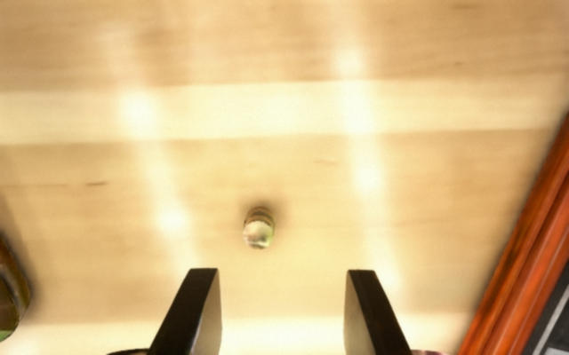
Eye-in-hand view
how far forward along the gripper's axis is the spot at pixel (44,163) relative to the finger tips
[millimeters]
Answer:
102 mm
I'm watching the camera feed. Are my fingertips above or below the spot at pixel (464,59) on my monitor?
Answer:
Below
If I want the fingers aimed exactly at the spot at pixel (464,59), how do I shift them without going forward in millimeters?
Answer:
87 mm right, then 63 mm up
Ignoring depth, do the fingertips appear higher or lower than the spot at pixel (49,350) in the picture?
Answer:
Higher
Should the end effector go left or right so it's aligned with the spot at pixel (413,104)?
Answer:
Right
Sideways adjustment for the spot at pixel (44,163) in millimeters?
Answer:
123 mm left
